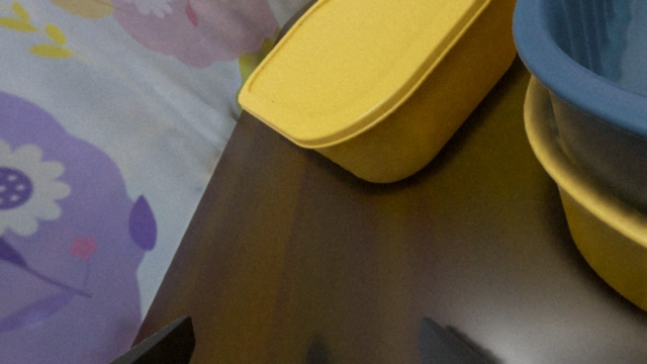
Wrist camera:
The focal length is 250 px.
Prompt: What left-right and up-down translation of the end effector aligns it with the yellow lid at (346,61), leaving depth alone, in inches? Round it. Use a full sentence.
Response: In its own frame, the gripper should go toward the yellow lid by 1 inch to the right and 4 inches up.

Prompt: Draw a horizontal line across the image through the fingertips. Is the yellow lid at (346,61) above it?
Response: Yes.

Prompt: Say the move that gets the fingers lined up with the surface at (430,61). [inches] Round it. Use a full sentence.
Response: Aligning the claw with the surface at (430,61) in the end effector's frame takes 2 inches to the right and 4 inches up.

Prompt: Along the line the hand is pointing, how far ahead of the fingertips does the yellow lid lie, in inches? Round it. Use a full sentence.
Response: Counting only the direction the gripper points, the yellow lid is ahead of the jaw tips by 4 inches.

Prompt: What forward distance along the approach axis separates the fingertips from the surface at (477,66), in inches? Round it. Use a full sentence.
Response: The remaining forward travel before the fingers are even with the surface at (477,66) is 3 inches.

